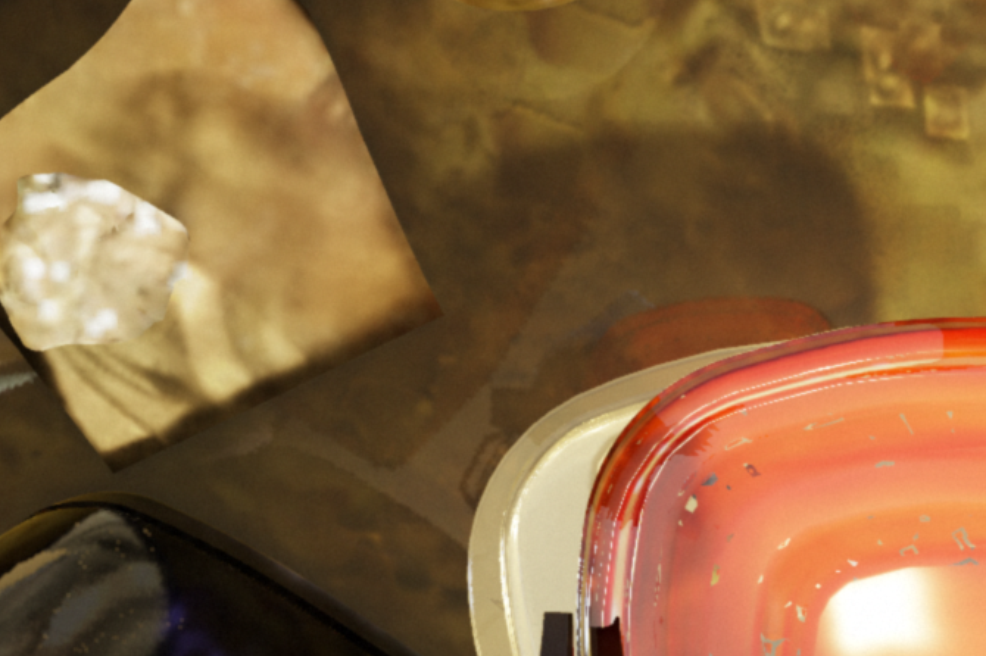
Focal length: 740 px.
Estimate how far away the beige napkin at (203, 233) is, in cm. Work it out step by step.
Actual size: about 14.1 cm
Opposite edges: (67, 69), (320, 374)
Size in pixels = sqrt((320 - 67)^2 + (374 - 69)^2) = 396 px
Depth = focal length * actual size / size in pixels = 740 * 14.1 / 396 = 26.3 cm
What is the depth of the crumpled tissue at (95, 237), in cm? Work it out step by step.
Actual size: about 6.1 cm
Opposite edges: (79, 343), (104, 179)
Size in pixels = sqrt((104 - 79)^2 + (343 - 179)^2) = 166 px
Depth = focal length * actual size / size in pixels = 740 * 6.1 / 166 = 27.2 cm
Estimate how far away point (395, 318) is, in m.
0.285
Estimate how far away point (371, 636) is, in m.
0.298
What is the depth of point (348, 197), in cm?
27.8
